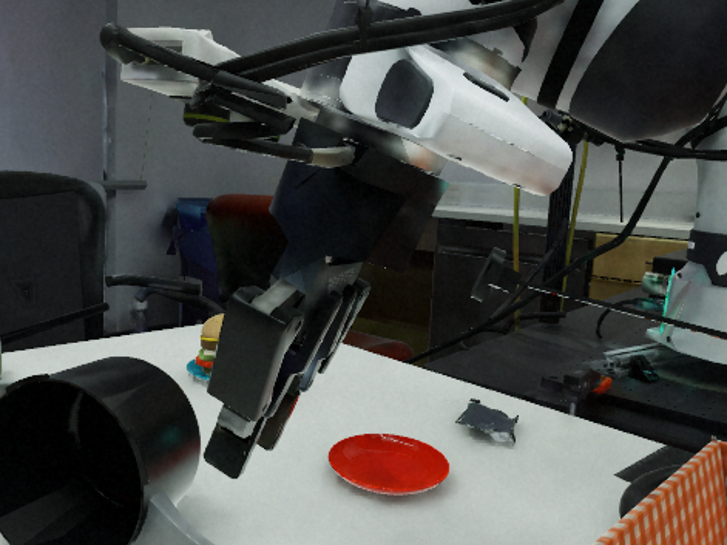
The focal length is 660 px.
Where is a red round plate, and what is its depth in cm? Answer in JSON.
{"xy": [425, 465], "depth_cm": 52.4}
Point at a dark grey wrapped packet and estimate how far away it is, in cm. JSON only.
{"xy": [485, 423], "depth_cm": 60.2}
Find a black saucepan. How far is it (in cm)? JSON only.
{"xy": [119, 440], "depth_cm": 44.5}
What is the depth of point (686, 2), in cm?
29.2
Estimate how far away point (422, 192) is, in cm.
28.7
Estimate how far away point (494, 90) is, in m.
0.248
